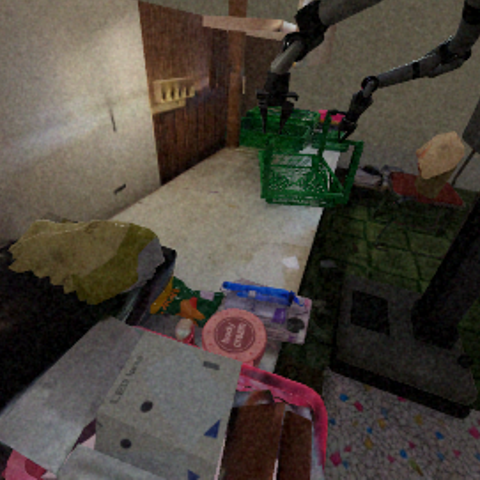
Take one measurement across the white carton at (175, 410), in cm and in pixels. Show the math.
Physical span ≈ 11.1 cm
Edge pixels: (109, 389), (226, 427)
Span in the image = √((226 − 109)² + (427 − 389)²) = 123 px
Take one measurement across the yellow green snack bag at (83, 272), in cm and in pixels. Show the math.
Physical span ≈ 10.3 cm
Edge pixels: (80, 301), (90, 223)
Span in the image = √((90 − 80)² + (301 − 223)²) = 79 px
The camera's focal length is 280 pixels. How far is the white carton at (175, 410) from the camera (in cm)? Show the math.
Distance from the camera = focal length × physical span ÷ span in the image = 280 × 11.1 ÷ 123 = 25.3 cm
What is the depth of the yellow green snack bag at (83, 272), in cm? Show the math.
Distance from the camera = focal length × physical span ÷ span in the image = 280 × 10.3 ÷ 79 = 36.5 cm
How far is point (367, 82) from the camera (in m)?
1.11
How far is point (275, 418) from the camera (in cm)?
26.7
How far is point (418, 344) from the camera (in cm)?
107.5
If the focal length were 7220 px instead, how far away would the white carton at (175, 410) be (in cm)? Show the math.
Distance from the camera = focal length × physical span ÷ span in the image = 7220 × 11.1 ÷ 123 = 651.6 cm
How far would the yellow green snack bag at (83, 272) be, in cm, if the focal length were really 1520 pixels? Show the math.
Distance from the camera = focal length × physical span ÷ span in the image = 1520 × 10.3 ÷ 79 = 198.2 cm
